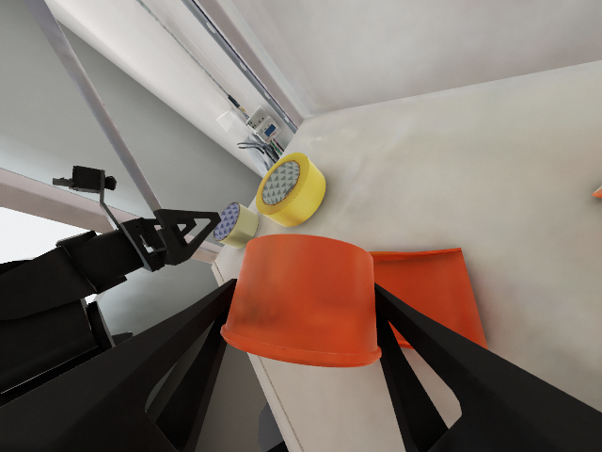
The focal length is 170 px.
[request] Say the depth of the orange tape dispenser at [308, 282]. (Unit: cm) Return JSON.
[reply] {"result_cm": 7}
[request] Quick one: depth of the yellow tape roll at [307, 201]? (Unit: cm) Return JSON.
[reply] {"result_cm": 24}
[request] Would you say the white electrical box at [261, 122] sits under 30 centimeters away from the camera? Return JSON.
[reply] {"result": false}
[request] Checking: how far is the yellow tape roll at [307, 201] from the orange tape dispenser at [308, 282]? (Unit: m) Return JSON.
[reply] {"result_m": 0.19}
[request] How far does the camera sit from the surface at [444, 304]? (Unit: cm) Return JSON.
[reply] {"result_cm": 13}
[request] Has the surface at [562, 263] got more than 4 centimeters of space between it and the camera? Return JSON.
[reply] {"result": true}
